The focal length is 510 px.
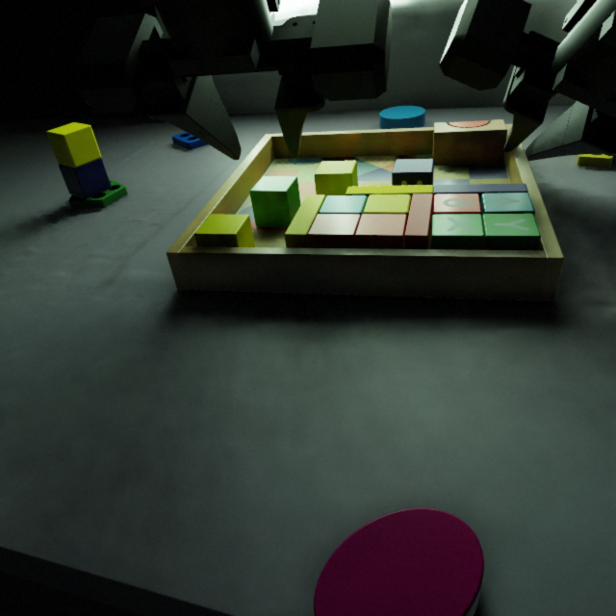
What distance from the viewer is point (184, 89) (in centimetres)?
31.6

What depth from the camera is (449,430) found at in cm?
22.3

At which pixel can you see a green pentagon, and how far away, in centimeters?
(96, 199), 46.6 centimeters

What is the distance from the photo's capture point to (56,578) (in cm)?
20.1

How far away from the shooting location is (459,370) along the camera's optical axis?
253 mm

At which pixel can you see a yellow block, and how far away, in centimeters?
[69,146], 44.1 centimeters

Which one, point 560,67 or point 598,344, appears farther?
point 560,67

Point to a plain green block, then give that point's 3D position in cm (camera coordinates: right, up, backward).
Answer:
[275, 207], at (-2.4, 7.4, -37.7)

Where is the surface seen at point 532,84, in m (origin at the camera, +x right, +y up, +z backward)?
(0.143, 0.143, -0.325)

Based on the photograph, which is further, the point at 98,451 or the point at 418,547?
the point at 98,451

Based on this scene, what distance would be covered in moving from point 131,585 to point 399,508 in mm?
102

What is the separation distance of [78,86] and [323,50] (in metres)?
0.150

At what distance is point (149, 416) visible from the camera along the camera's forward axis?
24.9cm

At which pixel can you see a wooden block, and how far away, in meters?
[474,139], 0.433 meters

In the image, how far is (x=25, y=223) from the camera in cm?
46.1

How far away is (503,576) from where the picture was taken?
172mm

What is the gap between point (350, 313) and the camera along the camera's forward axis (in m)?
0.300

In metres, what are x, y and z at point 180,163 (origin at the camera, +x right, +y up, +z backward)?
(-0.138, 0.157, -0.552)

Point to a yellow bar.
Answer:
(314, 204)

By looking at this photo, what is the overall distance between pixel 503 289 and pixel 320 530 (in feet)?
0.568

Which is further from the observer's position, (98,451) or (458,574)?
(98,451)

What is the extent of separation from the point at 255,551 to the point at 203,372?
107 millimetres
